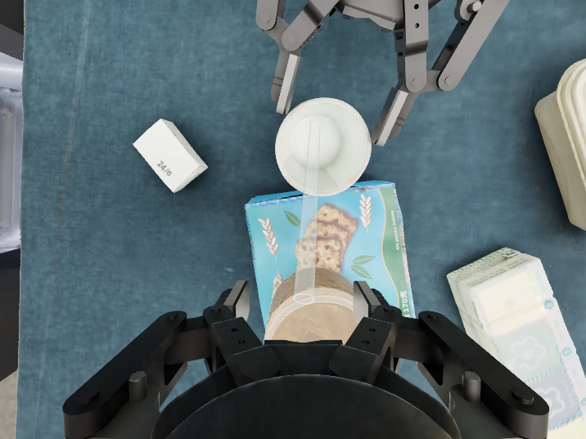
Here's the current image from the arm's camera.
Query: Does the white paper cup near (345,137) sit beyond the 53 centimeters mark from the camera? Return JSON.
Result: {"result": false}
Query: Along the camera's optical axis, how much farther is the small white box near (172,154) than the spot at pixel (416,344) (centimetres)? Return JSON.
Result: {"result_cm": 13.6}
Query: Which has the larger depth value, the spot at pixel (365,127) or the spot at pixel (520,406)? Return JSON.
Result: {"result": "spot at pixel (365,127)"}
